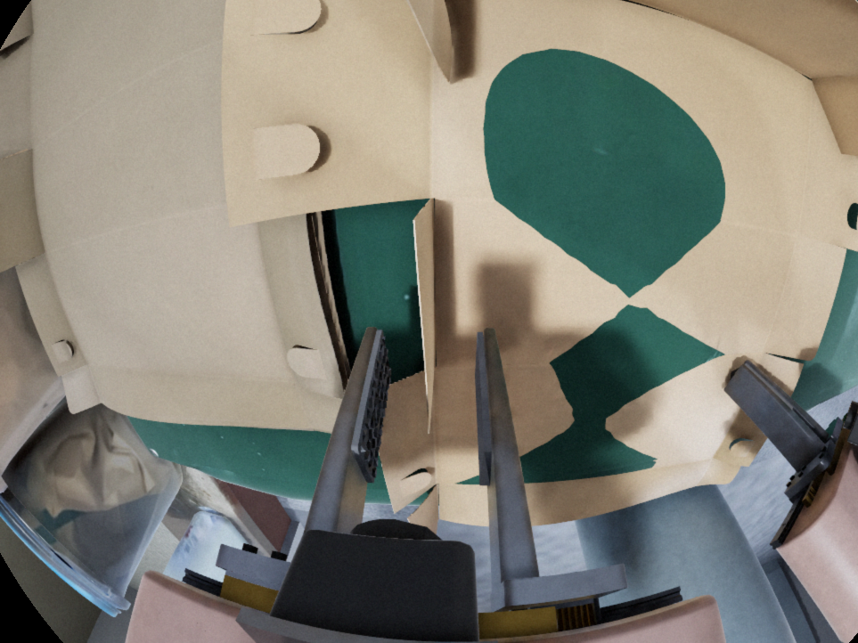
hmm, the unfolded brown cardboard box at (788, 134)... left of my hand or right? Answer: right
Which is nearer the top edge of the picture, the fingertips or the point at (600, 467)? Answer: the fingertips
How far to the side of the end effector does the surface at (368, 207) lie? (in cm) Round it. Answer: left 3
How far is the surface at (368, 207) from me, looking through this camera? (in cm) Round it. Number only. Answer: 16
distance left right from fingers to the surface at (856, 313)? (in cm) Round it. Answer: right 39
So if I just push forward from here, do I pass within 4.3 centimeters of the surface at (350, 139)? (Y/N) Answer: N
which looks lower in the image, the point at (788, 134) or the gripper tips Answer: the gripper tips
